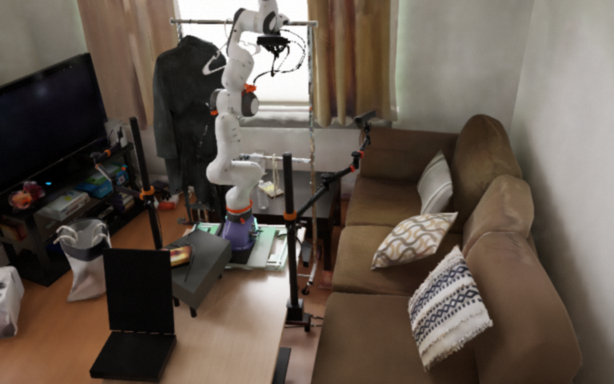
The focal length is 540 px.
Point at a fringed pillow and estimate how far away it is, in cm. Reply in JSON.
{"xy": [451, 322], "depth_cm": 217.4}
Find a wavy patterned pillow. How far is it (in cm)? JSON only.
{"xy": [419, 229], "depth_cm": 277.4}
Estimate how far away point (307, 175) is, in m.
3.759
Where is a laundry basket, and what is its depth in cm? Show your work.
Position in the image: (87, 237)
Edge pixels: (78, 220), (92, 297)
Apparent span = sqrt((92 - 78)^2 + (297 - 220)^2) = 78 px
Real span ≈ 49.6 cm
Depth = focal length * real span / apparent span = 540 * 49.6 / 78 = 343.4 cm
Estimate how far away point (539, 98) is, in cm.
319.9
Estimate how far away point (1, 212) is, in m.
3.326
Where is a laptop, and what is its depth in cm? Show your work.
Position in the image: (133, 278)
Edge pixels: (131, 376), (142, 249)
Apparent span = sqrt((142 - 131)^2 + (376 - 249)^2) = 127 px
Real span ≈ 45.9 cm
Depth = focal length * real span / apparent span = 540 * 45.9 / 127 = 195.2 cm
